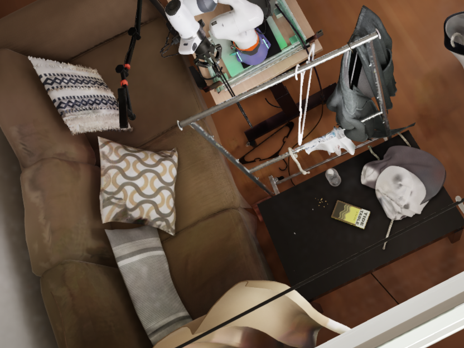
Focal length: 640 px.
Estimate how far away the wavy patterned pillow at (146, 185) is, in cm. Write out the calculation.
Real span: about 37.5 cm
Endpoints: (100, 184), (174, 187)
Span in pixels = sqrt((174 - 100)^2 + (187 - 184)^2) = 74 px
Depth = focal length * real span / span in pixels = 640 * 37.5 / 74 = 324.3 cm
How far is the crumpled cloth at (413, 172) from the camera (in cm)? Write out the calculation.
Real span: about 35.6 cm
Endpoints: (378, 200), (434, 156)
Span in pixels = sqrt((434 - 378)^2 + (200 - 156)^2) = 71 px
Depth = focal length * real span / span in pixels = 640 * 35.6 / 71 = 320.9 cm
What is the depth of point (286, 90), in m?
3.52
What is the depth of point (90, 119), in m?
3.38
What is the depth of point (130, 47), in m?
2.92
